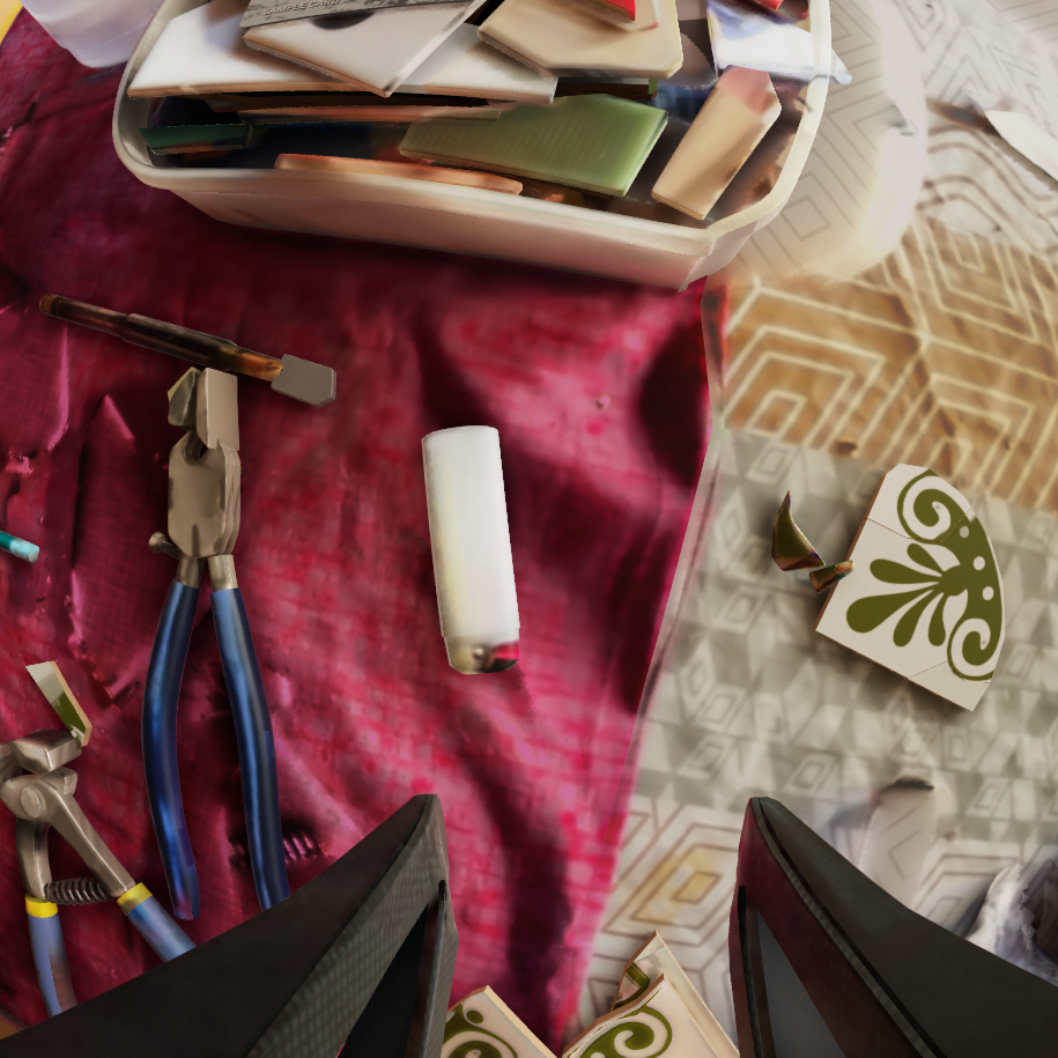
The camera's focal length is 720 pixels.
For my lab report, what is the width of the white cylinder at pixel column 475, row 546? In cm, please. Return JSON. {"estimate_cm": 2.5}
What would a ruler say the white cylinder at pixel column 475, row 546 is, lengthwise? In cm, please. Return JSON. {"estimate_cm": 7.7}
Seen from the camera, which is farther off, the tile scrap at pixel column 612, row 139 or the white cylinder at pixel column 475, row 546? Return JSON. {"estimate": "white cylinder"}
